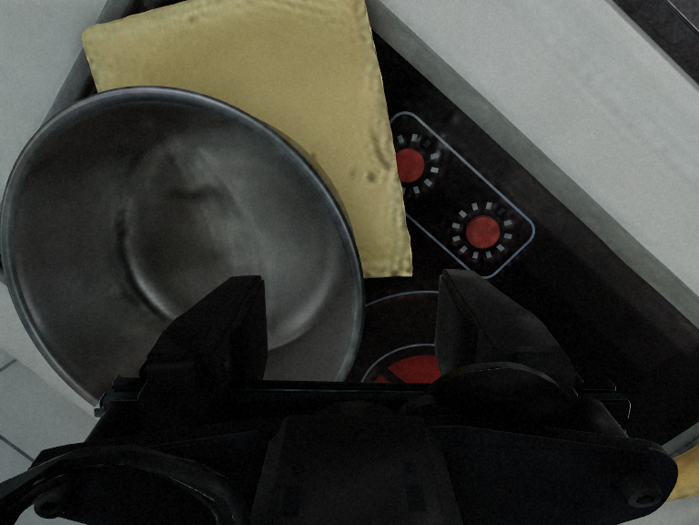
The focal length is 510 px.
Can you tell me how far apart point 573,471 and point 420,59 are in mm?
136

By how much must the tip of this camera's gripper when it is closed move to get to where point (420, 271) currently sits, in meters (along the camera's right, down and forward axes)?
(0.027, -0.011, 0.053)

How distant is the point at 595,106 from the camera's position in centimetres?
17.4

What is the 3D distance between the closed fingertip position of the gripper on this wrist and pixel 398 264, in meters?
0.051

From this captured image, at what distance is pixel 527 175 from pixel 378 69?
63 mm

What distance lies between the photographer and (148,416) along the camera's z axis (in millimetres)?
96

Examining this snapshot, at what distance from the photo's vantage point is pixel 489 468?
8.4cm

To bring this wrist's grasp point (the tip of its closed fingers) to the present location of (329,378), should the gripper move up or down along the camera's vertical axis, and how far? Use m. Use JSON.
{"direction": "down", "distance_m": 0.022}

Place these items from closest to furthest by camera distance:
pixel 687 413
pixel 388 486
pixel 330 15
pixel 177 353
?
pixel 388 486 < pixel 177 353 < pixel 330 15 < pixel 687 413

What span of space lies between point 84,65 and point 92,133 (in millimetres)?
52

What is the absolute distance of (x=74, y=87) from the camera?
19.7cm

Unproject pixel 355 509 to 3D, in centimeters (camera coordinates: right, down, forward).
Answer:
(0.1, 3.1, 6.5)

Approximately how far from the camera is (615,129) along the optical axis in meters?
0.175

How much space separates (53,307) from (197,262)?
0.174 ft

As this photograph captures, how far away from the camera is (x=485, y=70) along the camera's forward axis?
17.5 centimetres

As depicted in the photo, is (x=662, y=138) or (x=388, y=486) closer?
(x=388, y=486)

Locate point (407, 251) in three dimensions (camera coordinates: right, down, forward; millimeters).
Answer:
(21, -4, 190)

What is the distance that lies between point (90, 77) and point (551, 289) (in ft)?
0.628

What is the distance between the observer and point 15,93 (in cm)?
20.7

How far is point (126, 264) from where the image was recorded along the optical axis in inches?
8.14

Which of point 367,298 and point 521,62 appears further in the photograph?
point 367,298

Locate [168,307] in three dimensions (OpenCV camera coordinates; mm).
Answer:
(-75, 19, 214)

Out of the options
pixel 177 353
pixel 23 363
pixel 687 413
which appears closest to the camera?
pixel 177 353

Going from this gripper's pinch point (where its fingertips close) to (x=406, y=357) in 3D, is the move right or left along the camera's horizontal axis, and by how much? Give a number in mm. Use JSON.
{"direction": "right", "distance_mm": 23}

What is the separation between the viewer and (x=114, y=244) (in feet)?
0.663

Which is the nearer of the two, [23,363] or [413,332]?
[413,332]

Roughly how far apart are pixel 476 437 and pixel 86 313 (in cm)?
16.1
